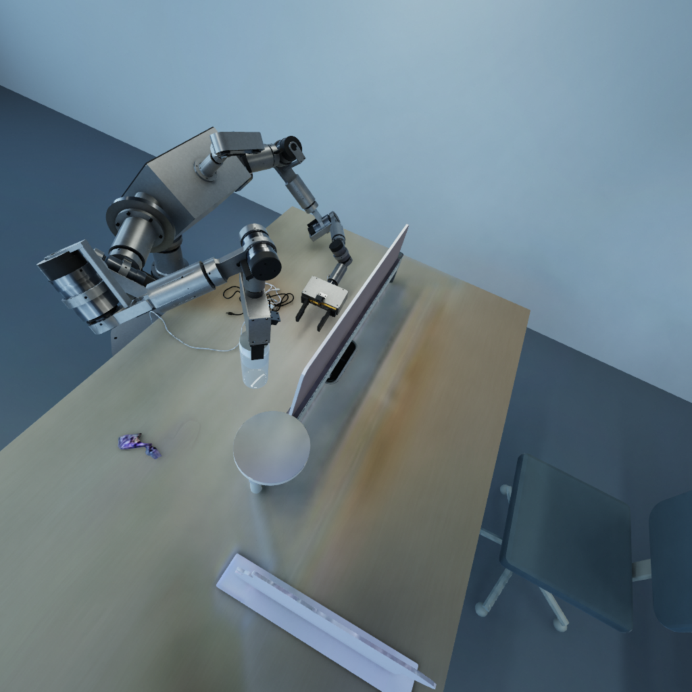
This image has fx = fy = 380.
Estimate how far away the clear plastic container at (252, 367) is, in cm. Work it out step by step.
True span ≈ 6.5 cm
Opposite edges: (241, 367), (268, 368)
Span in pixels = √((268 − 241)² + (368 − 367)²) = 27 px
Depth = focal length × true span / span in pixels = 380 × 6.5 / 27 = 91.5 cm
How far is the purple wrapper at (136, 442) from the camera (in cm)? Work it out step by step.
True span ≈ 11.0 cm
Opposite edges: (118, 437), (156, 448)
Span in pixels = √((156 − 118)² + (448 − 437)²) = 40 px
Depth = focal length × true span / span in pixels = 380 × 11.0 / 40 = 104.5 cm
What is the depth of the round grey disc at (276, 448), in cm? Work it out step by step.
True span ≈ 18.5 cm
Opposite edges: (233, 448), (310, 448)
Span in pixels = 310 − 233 = 77 px
Depth = focal length × true span / span in pixels = 380 × 18.5 / 77 = 91.3 cm
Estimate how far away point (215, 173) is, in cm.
112.1
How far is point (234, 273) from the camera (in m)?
0.67
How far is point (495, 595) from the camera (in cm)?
156.7
